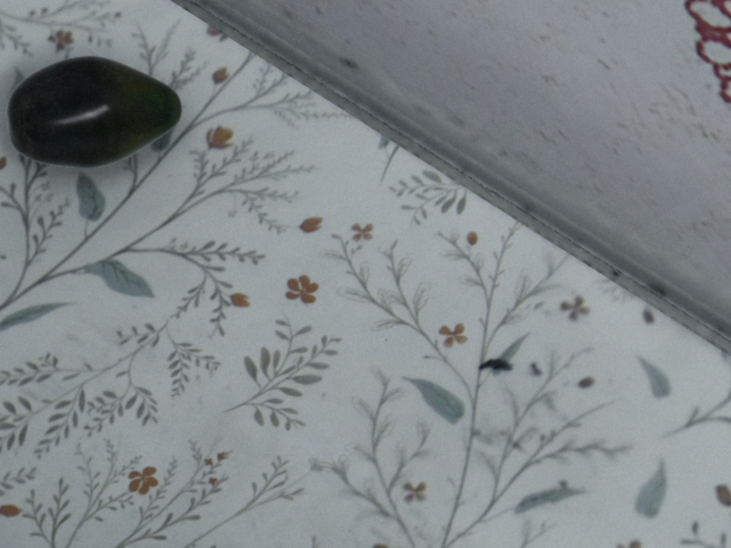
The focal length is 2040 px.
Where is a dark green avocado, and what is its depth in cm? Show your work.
Position in the image: (105, 121)
Opposite edges: (5, 112), (181, 112)
Size in the image = 181 − 5 = 176 px
Real size ≈ 9.1 cm
Distance = focal length × real size ÷ size in the image = 2040 × 9.1 ÷ 176 = 105.5 cm
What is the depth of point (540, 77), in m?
1.058
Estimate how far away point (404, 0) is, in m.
1.097
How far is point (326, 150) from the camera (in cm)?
107.2
